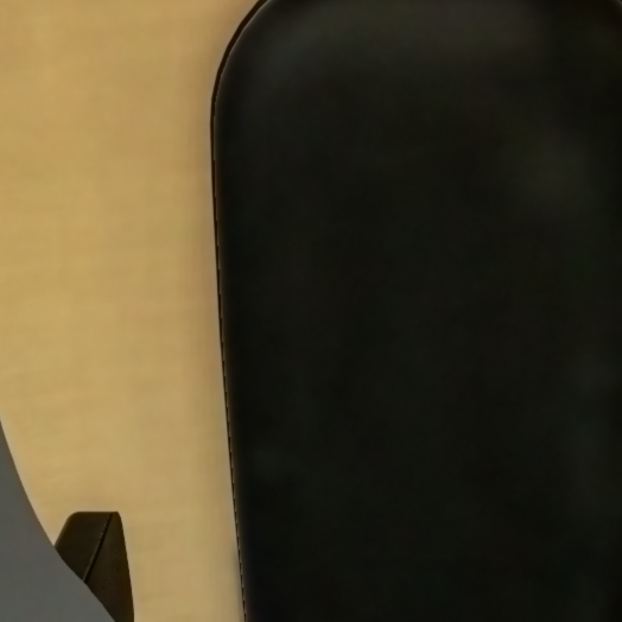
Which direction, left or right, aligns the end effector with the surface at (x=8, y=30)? Left
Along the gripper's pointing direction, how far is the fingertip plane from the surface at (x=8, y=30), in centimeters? 3.0 cm
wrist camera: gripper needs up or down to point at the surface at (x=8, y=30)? Up
